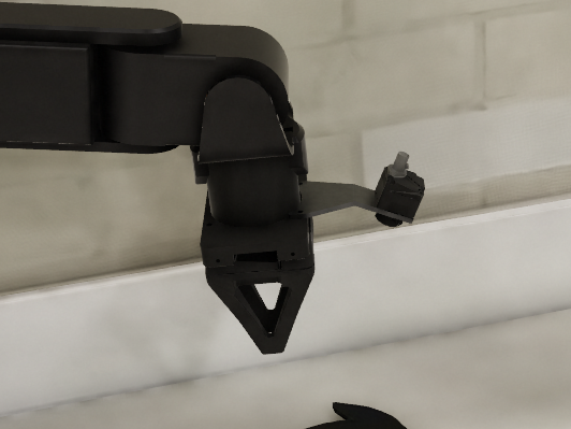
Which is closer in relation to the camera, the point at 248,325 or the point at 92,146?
the point at 92,146

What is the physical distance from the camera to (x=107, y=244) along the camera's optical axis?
3.228 feet

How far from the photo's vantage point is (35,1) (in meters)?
0.892

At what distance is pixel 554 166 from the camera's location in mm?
1044

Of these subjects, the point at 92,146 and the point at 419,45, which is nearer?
the point at 92,146

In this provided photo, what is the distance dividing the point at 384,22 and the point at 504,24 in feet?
0.320

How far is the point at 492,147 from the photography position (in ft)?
3.354

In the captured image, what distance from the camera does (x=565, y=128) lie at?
103.1 centimetres

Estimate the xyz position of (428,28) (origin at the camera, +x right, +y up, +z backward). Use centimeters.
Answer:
(11.0, 14.2, -96.6)

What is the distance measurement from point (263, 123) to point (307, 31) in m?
0.228

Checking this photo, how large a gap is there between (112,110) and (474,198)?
394 millimetres

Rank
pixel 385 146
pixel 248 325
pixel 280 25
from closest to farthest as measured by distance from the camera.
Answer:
pixel 248 325, pixel 280 25, pixel 385 146

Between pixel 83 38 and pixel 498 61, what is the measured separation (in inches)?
15.24

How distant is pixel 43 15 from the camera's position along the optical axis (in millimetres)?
741

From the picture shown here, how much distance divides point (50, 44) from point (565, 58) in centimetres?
45.3

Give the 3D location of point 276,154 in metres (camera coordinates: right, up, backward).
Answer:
(-0.005, 0.035, -0.744)

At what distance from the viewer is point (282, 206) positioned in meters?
0.774

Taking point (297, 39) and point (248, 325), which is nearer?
point (248, 325)

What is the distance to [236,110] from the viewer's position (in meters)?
0.729

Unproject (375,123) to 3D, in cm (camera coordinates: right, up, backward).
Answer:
(7.0, 7.1, -99.0)

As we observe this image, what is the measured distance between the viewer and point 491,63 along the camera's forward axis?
3.248ft

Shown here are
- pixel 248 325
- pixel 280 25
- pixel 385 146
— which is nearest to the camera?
pixel 248 325

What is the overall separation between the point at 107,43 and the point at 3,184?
10.07 inches
